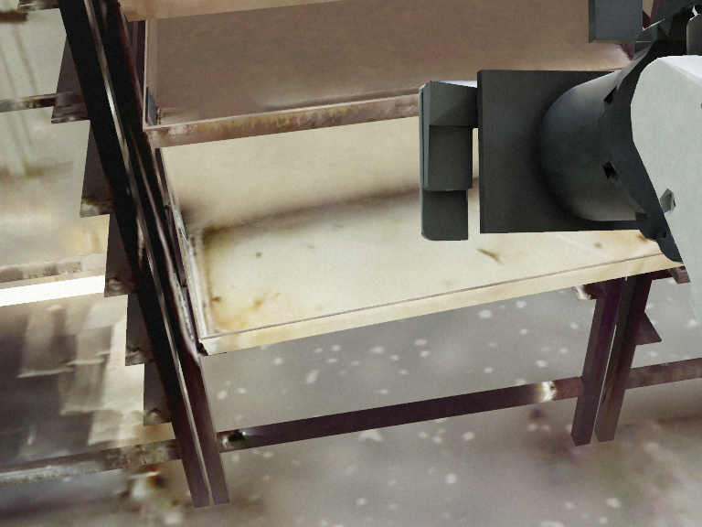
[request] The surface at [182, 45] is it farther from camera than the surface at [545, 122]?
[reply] yes
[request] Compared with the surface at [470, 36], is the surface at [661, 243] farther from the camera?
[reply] no
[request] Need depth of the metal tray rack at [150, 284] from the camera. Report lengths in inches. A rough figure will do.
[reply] Its depth is about 35 inches.
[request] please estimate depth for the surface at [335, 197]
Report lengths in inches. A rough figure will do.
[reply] Looks like 33 inches.
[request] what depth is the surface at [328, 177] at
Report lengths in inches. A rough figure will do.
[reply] Roughly 34 inches from the viewpoint.
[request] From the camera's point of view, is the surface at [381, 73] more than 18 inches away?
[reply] yes
